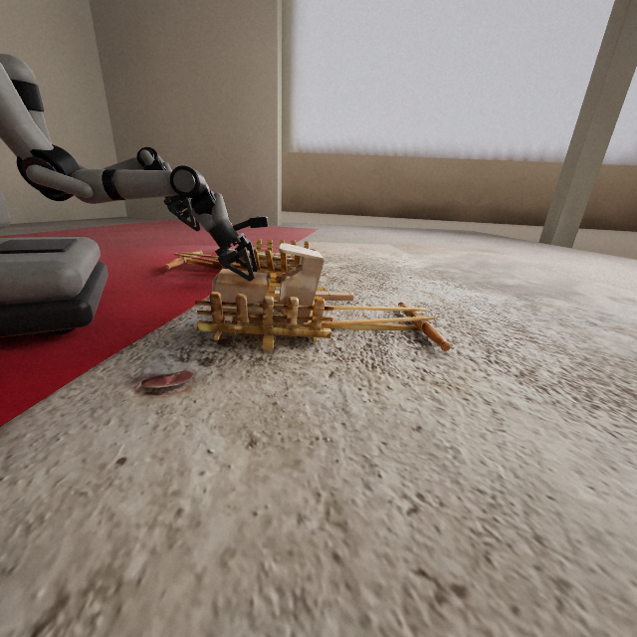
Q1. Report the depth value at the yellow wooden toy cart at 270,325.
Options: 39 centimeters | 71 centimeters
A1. 71 centimeters

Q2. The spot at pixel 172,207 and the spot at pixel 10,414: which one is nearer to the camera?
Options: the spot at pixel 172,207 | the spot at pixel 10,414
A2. the spot at pixel 10,414

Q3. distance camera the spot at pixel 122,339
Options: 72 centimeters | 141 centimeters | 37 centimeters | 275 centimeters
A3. 72 centimeters

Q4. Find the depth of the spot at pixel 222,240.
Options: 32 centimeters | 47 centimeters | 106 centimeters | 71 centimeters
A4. 71 centimeters

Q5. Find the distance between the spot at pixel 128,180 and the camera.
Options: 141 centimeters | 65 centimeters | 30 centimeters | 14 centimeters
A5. 65 centimeters

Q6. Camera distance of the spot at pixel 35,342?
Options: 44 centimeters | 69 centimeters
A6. 69 centimeters

